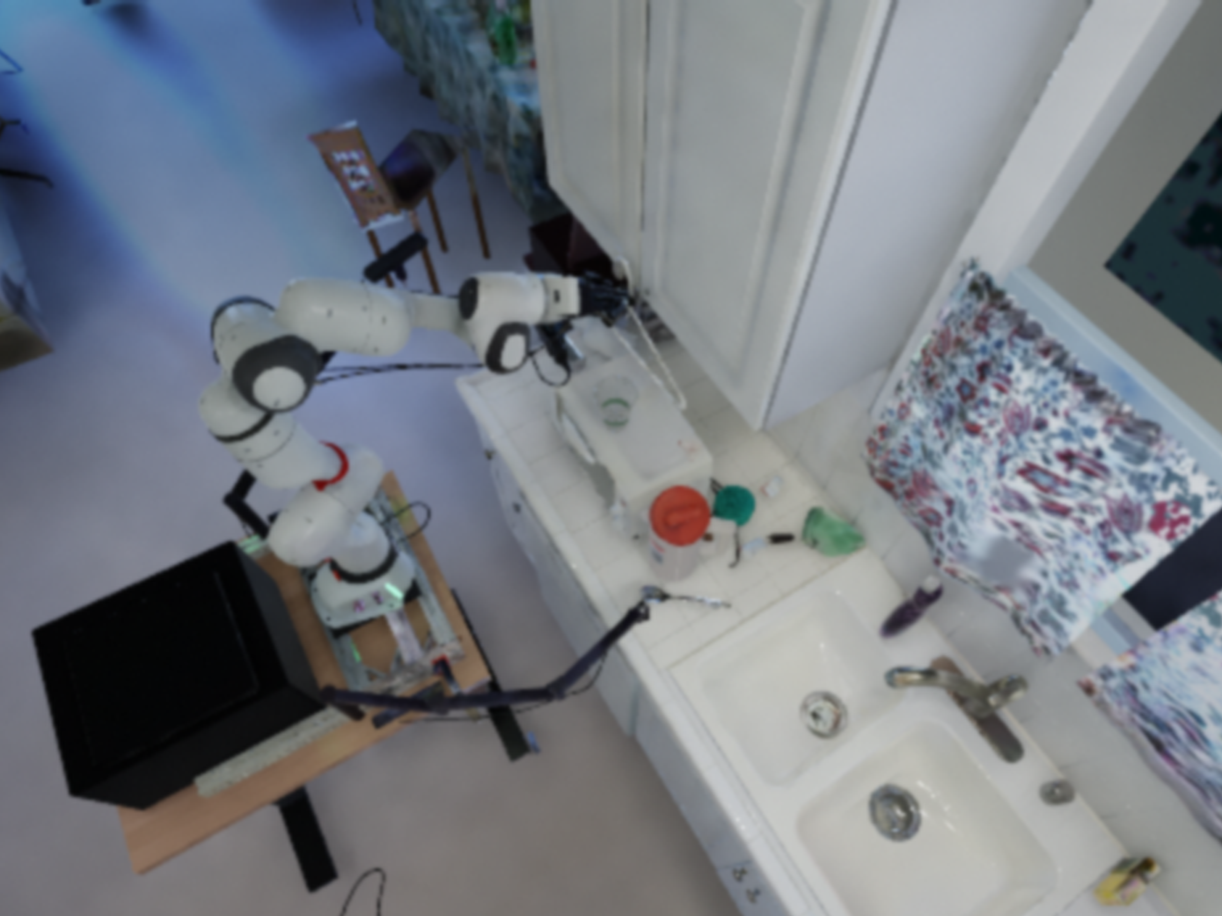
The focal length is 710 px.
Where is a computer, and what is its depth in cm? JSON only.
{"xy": [167, 648], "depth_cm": 132.2}
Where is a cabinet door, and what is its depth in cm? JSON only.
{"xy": [737, 69], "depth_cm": 84.6}
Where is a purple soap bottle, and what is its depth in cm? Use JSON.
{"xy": [917, 611], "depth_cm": 145.9}
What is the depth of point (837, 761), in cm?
146.9
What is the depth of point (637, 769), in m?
2.320
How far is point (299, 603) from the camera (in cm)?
162.2
